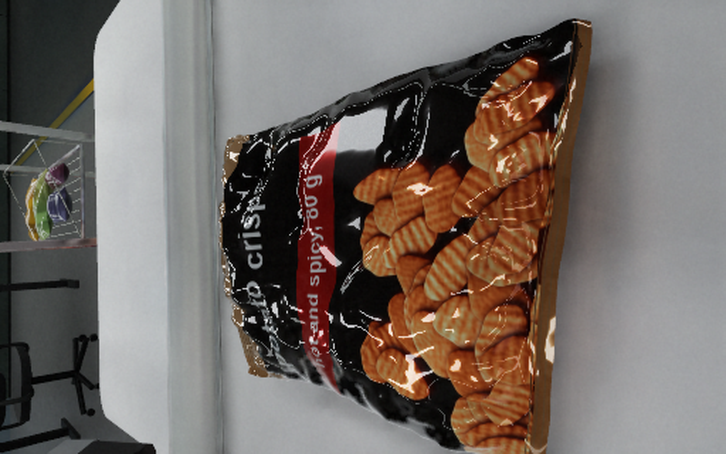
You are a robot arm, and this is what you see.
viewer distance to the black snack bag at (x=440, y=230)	18.2 centimetres
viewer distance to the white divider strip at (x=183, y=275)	41.1 centimetres
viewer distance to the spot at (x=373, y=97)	21.6 centimetres
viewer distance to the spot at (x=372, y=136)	21.0 centimetres
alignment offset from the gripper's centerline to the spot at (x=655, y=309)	right by 10.6 centimetres, up by 1.6 centimetres
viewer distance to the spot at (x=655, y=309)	17.0 centimetres
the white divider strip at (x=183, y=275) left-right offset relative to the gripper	left by 16.4 centimetres
